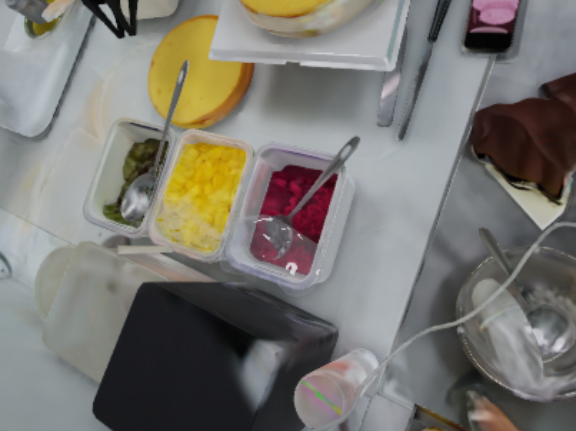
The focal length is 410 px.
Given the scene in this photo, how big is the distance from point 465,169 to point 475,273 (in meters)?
0.18

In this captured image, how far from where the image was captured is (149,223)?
72.3cm

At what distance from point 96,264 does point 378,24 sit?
0.56 meters

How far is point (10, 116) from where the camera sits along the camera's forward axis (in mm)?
1022

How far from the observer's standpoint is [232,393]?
18.04 inches

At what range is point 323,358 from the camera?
2.034 ft

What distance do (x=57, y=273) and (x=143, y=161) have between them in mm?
261

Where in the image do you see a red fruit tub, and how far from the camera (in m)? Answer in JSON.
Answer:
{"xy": [270, 257], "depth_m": 0.607}

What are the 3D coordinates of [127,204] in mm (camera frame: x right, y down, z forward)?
(-291, -20, 767)

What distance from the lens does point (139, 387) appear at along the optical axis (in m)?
0.51

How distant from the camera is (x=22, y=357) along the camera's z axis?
0.67 metres

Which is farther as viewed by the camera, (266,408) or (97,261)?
(97,261)

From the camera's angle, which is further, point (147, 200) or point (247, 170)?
point (147, 200)

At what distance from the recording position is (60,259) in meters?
0.80

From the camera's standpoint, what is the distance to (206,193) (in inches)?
27.61

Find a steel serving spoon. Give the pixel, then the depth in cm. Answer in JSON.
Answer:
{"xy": [140, 201], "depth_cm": 76.6}

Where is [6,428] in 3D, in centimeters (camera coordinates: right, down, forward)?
(-33.0, 25.1, 50.7)

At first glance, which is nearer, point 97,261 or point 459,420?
point 459,420

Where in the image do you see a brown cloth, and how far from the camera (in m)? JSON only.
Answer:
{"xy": [545, 156], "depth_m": 0.566}

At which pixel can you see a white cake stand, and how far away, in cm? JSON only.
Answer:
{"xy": [386, 26], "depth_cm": 55.0}

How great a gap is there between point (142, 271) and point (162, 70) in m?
0.46
